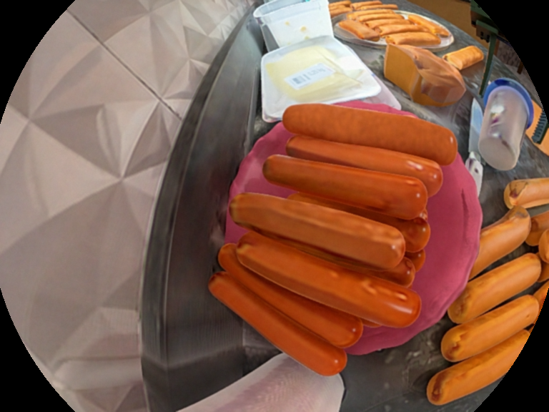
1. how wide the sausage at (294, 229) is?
2.7 cm
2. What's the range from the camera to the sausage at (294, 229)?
10.6 cm
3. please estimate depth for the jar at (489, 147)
10.5 cm
